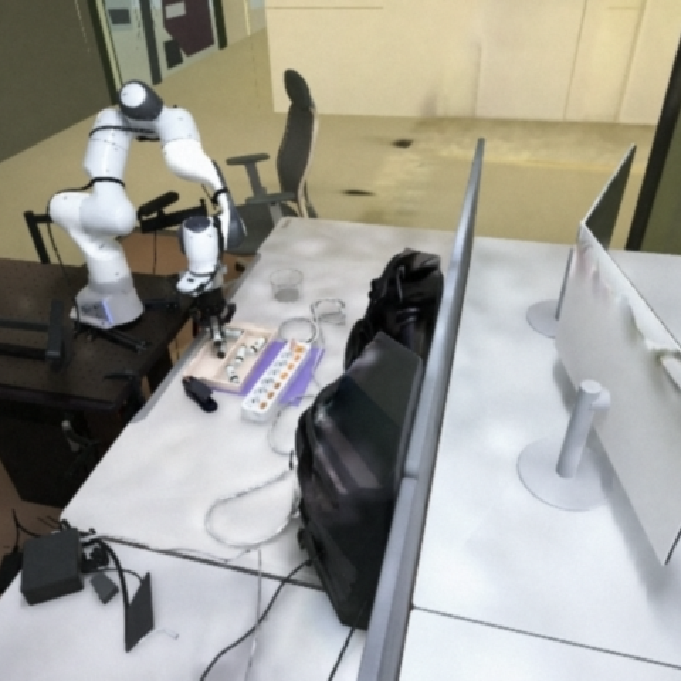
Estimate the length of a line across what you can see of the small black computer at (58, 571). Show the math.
True span ≈ 13.7 cm
Edges: (48, 533), (65, 595)
Span in pixels = √((65 - 48)² + (595 - 533)²) = 64 px
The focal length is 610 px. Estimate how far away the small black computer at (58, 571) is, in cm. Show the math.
Distance = focal length · true span / span in pixels = 610 · 13.7 / 64 = 130.6 cm
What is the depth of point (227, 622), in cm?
117.2
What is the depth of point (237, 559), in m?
1.280
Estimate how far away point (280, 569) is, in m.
1.259
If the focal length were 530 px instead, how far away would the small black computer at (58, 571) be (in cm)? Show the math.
Distance = focal length · true span / span in pixels = 530 · 13.7 / 64 = 113.5 cm
